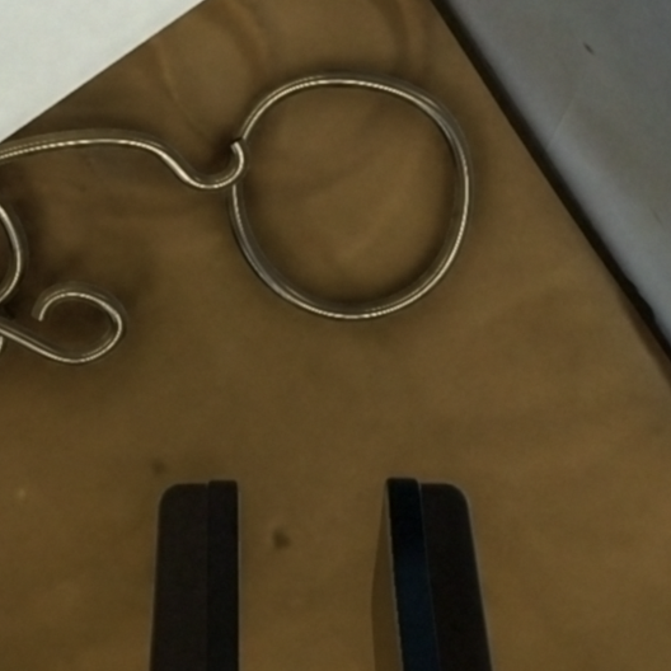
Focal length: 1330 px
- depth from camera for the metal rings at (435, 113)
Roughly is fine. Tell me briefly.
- The camera is 17 cm from the metal rings at (435, 113).
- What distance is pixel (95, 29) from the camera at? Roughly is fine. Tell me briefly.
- Estimated at 7 cm.
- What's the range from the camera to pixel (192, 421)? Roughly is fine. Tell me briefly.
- I'd estimate 19 cm.
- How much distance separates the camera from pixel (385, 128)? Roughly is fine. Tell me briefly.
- 17 cm, roughly.
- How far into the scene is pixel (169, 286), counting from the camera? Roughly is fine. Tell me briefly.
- Looks like 18 cm.
